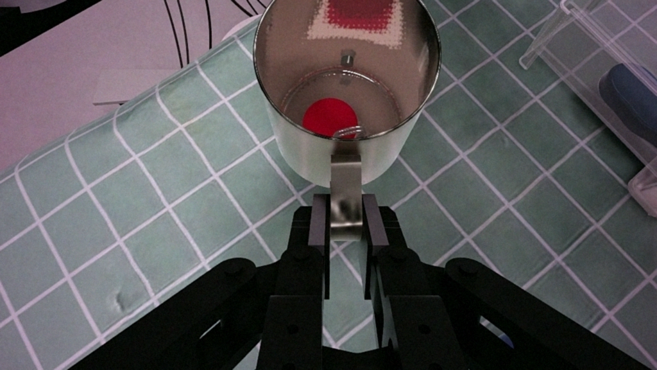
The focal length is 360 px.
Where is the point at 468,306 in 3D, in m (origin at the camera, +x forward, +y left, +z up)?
(0.095, -0.037, -0.032)

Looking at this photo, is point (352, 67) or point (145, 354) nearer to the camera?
point (145, 354)

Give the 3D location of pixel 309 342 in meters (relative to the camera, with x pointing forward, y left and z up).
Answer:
(0.071, 0.004, -0.031)

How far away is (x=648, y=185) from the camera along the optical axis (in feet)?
0.821

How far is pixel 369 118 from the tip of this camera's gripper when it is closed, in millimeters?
80

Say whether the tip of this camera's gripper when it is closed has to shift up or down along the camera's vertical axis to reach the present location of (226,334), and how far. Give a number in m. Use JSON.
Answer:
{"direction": "down", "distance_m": 0.027}

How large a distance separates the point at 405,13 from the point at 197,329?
127mm

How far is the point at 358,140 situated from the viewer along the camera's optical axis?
4.58 inches

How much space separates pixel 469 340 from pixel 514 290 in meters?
0.021

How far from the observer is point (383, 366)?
73mm

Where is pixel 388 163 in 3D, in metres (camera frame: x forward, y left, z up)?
(0.173, -0.029, 0.010)

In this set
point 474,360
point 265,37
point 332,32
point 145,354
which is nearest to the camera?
point 145,354

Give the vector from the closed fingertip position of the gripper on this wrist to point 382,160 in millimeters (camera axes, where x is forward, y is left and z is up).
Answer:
(14, -17, 25)

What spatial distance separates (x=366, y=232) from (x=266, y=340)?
0.053 meters

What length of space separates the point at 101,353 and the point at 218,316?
0.024 meters

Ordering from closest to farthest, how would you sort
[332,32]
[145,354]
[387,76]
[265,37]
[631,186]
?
1. [145,354]
2. [265,37]
3. [332,32]
4. [387,76]
5. [631,186]

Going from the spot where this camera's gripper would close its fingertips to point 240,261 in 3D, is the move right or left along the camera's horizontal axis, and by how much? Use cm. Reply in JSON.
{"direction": "left", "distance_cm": 3.1}

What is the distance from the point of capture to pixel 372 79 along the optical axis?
0.203 meters

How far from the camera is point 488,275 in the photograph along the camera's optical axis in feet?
0.315

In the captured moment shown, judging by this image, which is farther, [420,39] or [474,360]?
[420,39]

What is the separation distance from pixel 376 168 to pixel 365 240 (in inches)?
2.24

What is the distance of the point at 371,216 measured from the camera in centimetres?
12.5

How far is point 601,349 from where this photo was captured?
0.246ft

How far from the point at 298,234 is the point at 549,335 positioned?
74 mm

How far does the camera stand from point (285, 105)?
0.201 m

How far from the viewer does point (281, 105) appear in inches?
7.85
